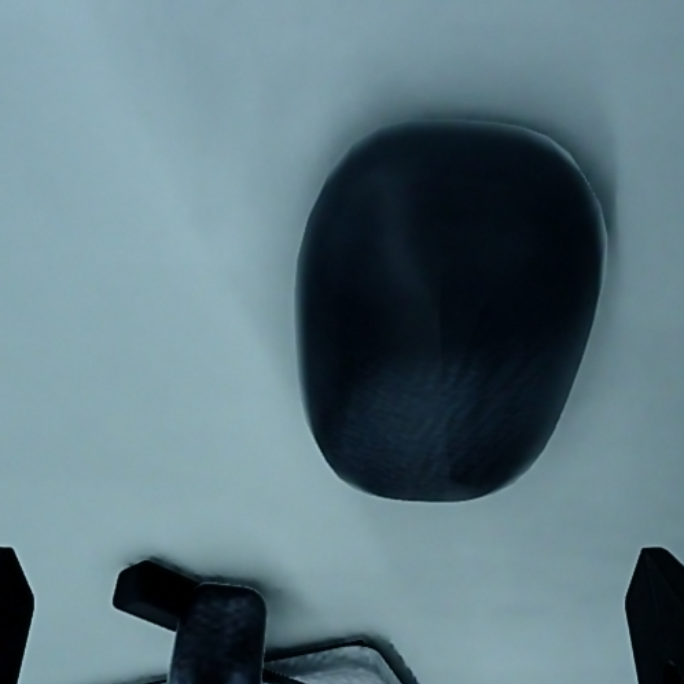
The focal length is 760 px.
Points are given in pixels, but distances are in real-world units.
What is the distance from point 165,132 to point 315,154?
0.026 m

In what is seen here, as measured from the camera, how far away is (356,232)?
12.3 centimetres

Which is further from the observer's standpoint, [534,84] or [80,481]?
[80,481]

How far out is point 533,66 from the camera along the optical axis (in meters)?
0.121

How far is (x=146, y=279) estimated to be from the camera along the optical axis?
159 millimetres

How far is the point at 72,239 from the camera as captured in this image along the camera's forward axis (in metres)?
0.151

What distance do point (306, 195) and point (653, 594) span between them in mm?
88

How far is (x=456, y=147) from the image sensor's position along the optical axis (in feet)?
0.388

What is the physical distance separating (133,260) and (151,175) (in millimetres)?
22

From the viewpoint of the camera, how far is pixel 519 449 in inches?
6.36

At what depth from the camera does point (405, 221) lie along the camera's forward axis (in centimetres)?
11.9

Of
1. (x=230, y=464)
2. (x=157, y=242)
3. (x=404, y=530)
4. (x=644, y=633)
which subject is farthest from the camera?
(x=404, y=530)

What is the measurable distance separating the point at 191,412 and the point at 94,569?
0.099 meters

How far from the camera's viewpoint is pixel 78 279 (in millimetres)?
159

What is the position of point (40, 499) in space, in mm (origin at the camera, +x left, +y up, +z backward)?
(88, -46, -225)

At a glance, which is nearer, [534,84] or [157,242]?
[534,84]

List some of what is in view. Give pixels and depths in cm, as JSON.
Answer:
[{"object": "black power adapter", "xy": [227, 648], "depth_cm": 24.2}, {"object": "black computer mouse", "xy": [467, 279], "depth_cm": 12.4}]

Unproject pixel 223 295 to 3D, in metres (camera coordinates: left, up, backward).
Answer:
(0.025, 0.010, -0.162)
